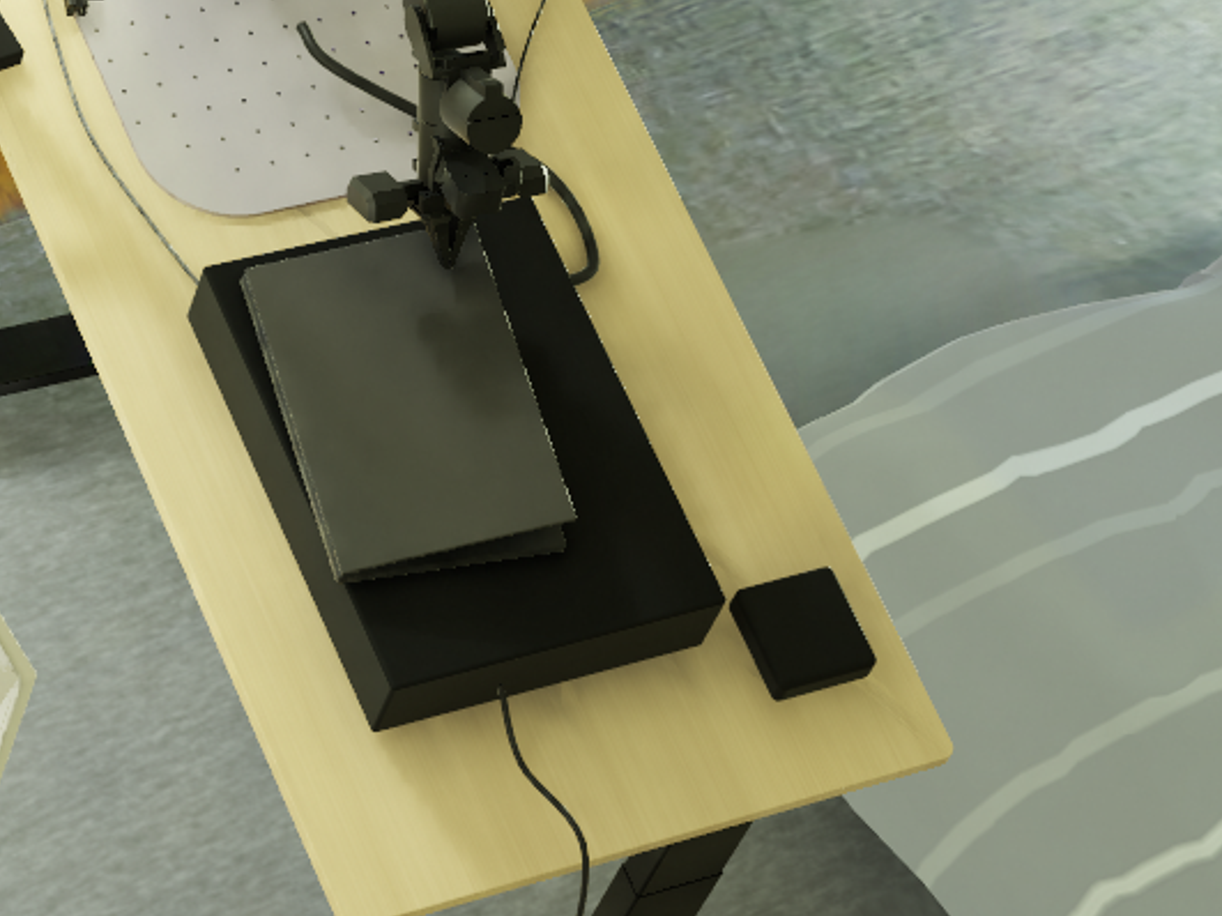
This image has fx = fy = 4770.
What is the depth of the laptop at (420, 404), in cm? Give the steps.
Physical size ≈ 23.6 cm
Endpoints: (292, 446), (526, 371)
Apparent size = sqrt((526 - 292)^2 + (446 - 371)^2) = 246 px
Depth = focal length * physical size / apparent size = 4770 * 23.6 / 246 = 457.6 cm
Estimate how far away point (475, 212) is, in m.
4.459
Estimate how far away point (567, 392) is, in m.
4.607
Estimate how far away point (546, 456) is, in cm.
448.4
